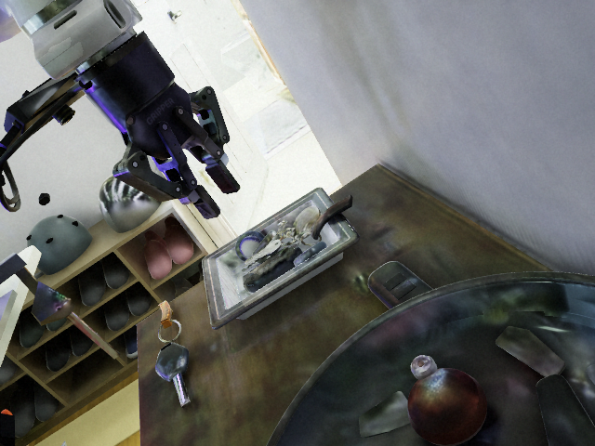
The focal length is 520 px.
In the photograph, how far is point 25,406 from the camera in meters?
1.956

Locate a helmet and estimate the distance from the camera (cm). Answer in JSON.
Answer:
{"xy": [52, 232], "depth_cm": 179.4}

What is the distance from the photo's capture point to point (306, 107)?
0.842 m

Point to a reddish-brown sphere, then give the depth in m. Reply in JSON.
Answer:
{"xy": [448, 404], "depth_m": 0.292}

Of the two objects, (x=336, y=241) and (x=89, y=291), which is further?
(x=89, y=291)

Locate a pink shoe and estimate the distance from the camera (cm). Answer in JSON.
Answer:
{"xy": [155, 255], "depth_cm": 190.9}

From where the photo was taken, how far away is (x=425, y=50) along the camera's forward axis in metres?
0.355

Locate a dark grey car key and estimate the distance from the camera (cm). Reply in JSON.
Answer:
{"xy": [169, 371], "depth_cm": 49.6}

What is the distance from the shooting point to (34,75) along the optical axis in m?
1.797

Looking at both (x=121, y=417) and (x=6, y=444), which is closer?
(x=6, y=444)

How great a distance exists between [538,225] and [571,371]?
105 mm

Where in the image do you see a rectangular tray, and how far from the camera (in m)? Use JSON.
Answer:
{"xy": [237, 299], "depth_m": 0.542}

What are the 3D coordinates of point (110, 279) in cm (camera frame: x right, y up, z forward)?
(-65.4, -19.6, 182.5)

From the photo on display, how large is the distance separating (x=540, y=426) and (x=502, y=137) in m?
0.172

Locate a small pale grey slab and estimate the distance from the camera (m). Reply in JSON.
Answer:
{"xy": [373, 425], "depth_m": 0.331}

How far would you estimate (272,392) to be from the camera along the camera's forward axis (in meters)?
0.422

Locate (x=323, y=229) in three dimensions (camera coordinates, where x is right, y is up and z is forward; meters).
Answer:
(0.028, -0.006, 0.559)

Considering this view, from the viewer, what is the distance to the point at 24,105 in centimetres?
46.1

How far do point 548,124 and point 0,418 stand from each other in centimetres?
68.0

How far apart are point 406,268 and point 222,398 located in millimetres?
191

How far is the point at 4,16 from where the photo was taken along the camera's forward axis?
439mm

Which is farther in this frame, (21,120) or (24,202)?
(24,202)

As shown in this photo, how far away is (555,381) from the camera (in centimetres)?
28.5
